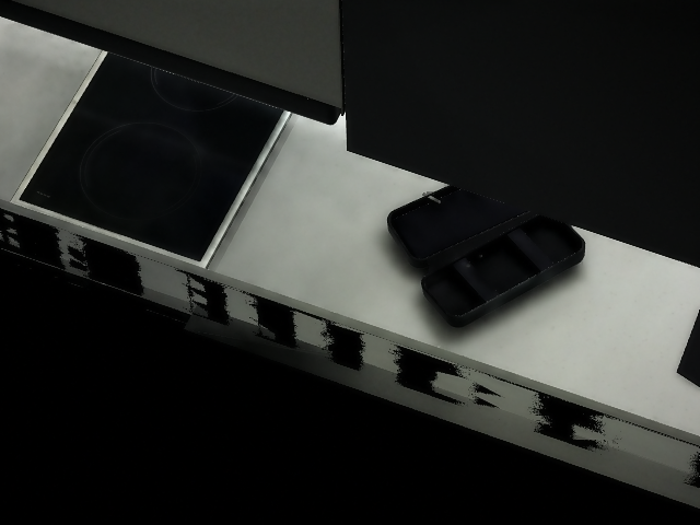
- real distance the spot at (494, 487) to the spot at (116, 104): 0.77 m
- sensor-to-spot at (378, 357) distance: 3.62 m
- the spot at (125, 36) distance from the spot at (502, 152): 0.48 m
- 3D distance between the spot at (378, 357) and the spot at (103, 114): 0.59 m
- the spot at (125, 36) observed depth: 3.23 m
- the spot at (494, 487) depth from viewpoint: 3.80 m
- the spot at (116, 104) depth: 3.90 m
